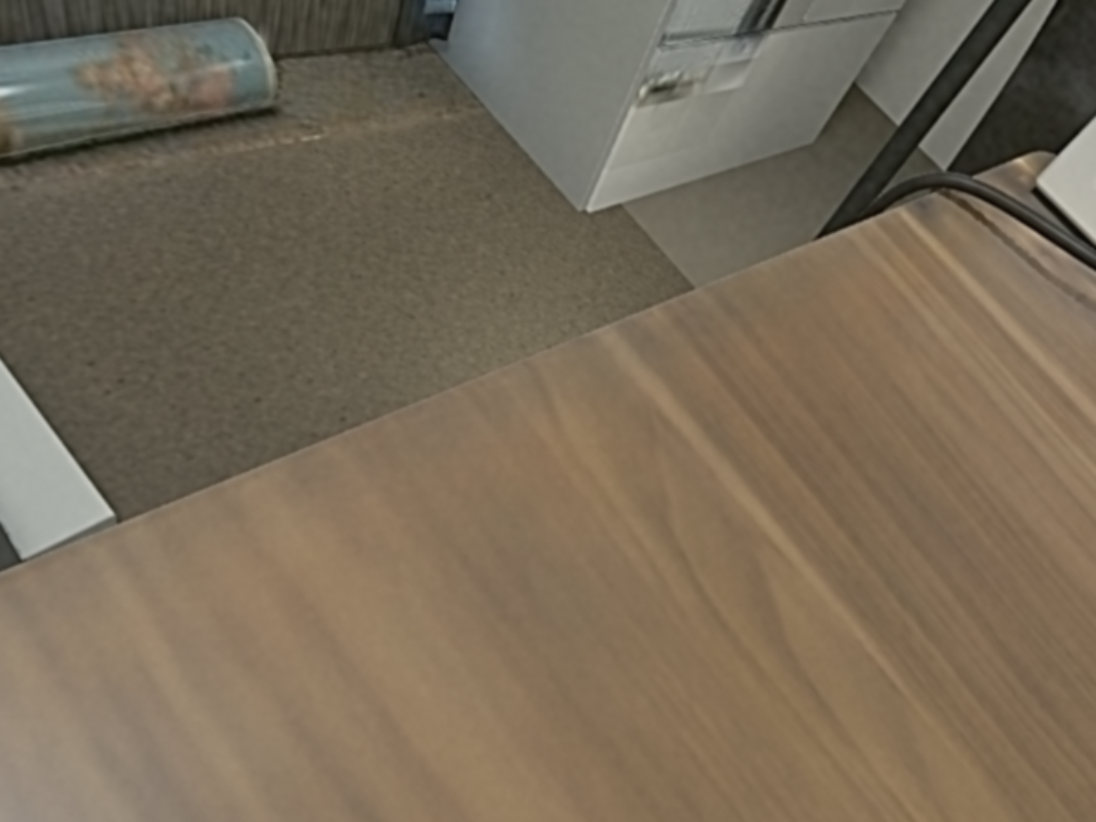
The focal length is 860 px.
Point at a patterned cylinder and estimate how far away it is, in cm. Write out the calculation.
Location: (69, 91)
Endpoints: (91, 35), (103, 135)
Span in pixels = sqrt((103 - 91)^2 + (135 - 35)^2) = 101 px
Physical span ≈ 13.9 cm
Depth = focal length * physical span / span in pixels = 860 * 13.9 / 101 = 118.4 cm
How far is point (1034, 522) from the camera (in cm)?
27.7
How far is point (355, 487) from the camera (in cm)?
18.7
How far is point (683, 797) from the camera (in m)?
0.18
